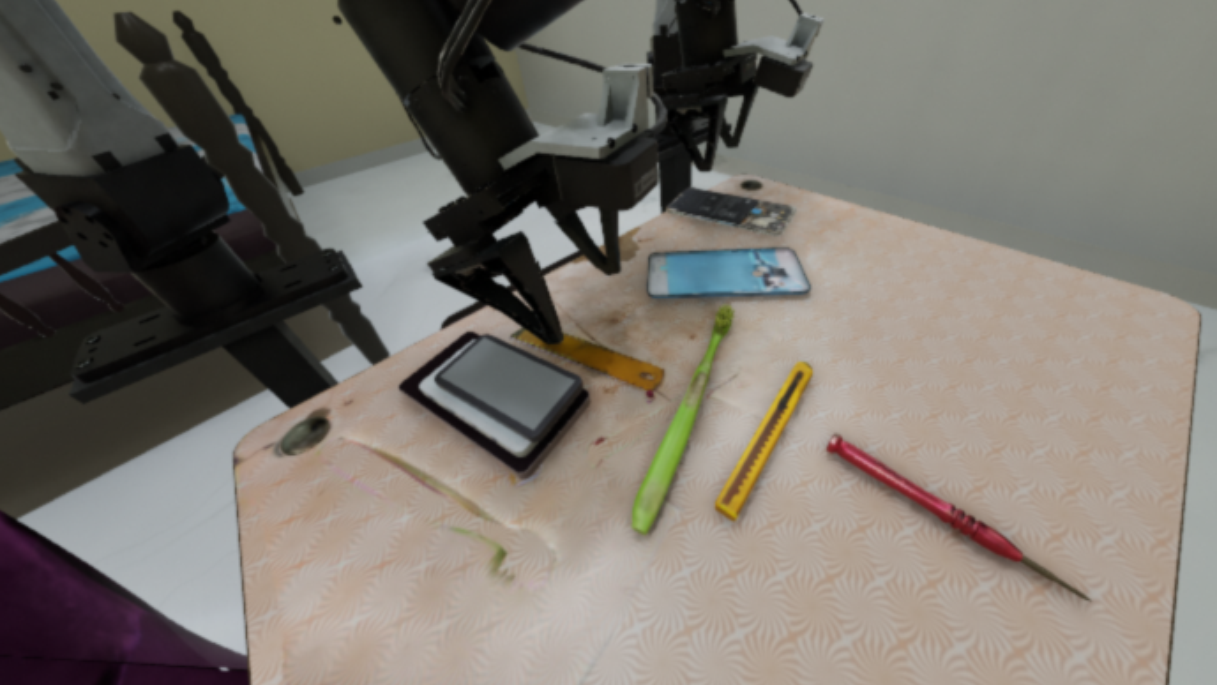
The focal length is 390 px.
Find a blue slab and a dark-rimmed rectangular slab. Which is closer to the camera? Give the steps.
Blue slab: pixel (696, 265), depth ≈ 41.4 cm
Dark-rimmed rectangular slab: pixel (410, 385), depth ≈ 30.7 cm
Depths: 30.7 < 41.4
Answer: dark-rimmed rectangular slab
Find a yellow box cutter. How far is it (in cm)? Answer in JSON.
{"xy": [751, 472], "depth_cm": 23.7}
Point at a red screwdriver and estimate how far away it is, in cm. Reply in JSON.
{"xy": [928, 500], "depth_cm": 21.6}
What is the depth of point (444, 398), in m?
0.29
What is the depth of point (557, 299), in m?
0.39
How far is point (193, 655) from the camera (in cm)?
31.3
